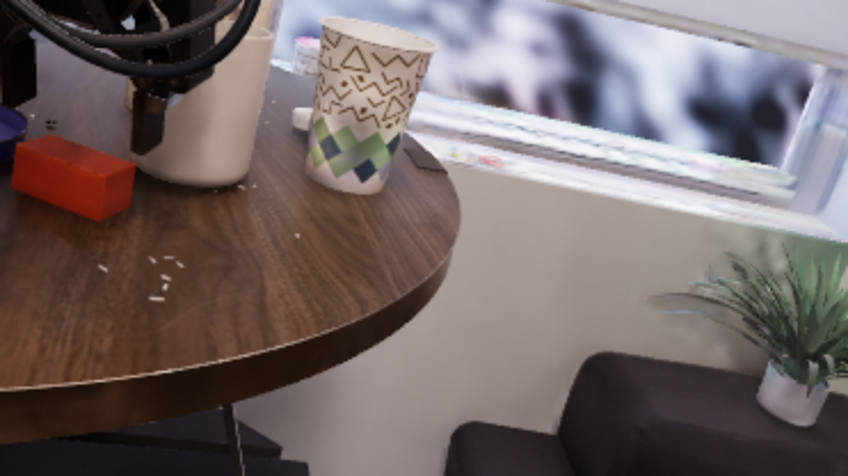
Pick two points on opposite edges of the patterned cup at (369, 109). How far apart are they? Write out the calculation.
Physical size ≈ 6.9 cm
Endpoints: (313, 98), (408, 117)
Size in the image = √((408 − 313)² + (117 − 98)²) = 97 px
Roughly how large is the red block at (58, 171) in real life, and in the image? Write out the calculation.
Physical size ≈ 6.8 cm
Endpoints: (13, 156), (130, 197)
Size in the image = √((130 − 13)² + (197 − 156)²) = 124 px
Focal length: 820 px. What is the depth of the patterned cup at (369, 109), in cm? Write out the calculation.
Distance from the camera = focal length × physical size / size in the image = 820 × 6.9 / 97 = 58.3 cm
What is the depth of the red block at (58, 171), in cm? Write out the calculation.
Distance from the camera = focal length × physical size / size in the image = 820 × 6.8 / 124 = 45.0 cm
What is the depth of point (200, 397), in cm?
35.1
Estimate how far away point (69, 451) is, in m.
0.876
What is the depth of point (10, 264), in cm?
38.8
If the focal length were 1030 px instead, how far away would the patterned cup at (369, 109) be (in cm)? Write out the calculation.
Distance from the camera = focal length × physical size / size in the image = 1030 × 6.9 / 97 = 73.3 cm
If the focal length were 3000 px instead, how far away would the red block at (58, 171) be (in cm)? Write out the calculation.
Distance from the camera = focal length × physical size / size in the image = 3000 × 6.8 / 124 = 164.5 cm
